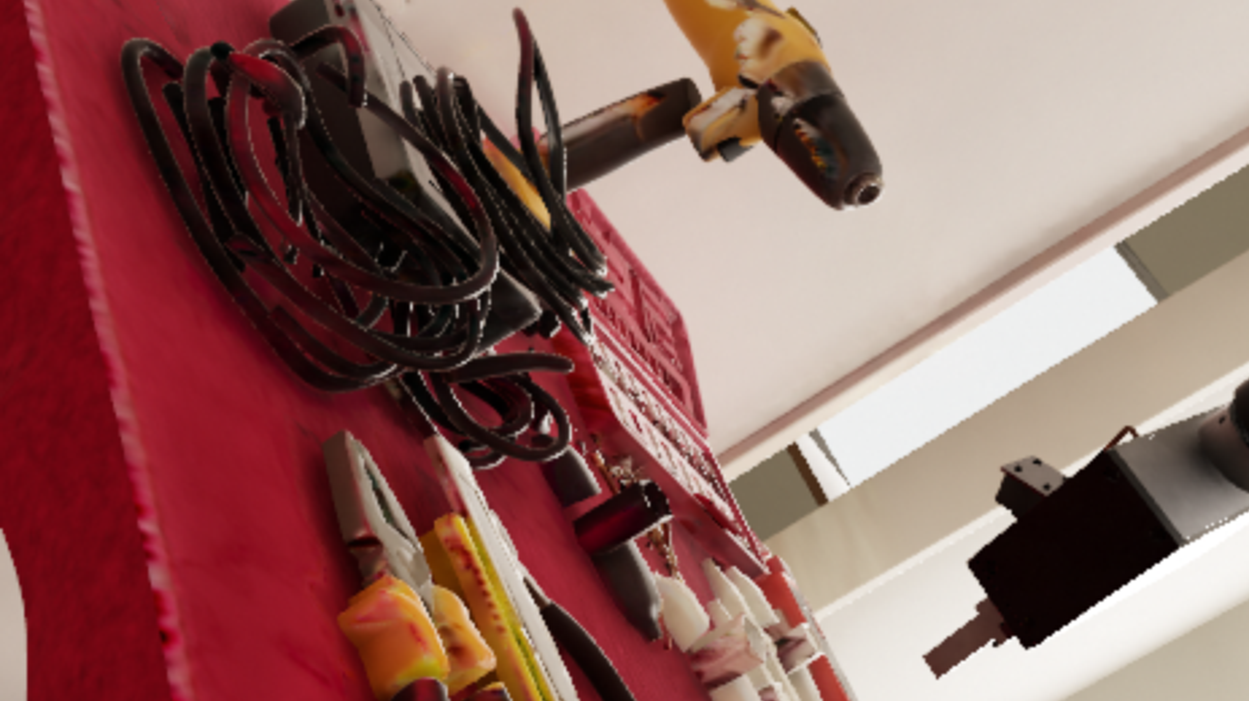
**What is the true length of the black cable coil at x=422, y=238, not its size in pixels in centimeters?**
12.1 cm.

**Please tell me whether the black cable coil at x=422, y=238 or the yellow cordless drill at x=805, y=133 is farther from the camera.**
The yellow cordless drill.

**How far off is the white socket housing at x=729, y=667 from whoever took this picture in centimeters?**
55.6 cm.

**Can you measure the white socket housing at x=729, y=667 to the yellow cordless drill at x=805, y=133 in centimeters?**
25.2 cm.

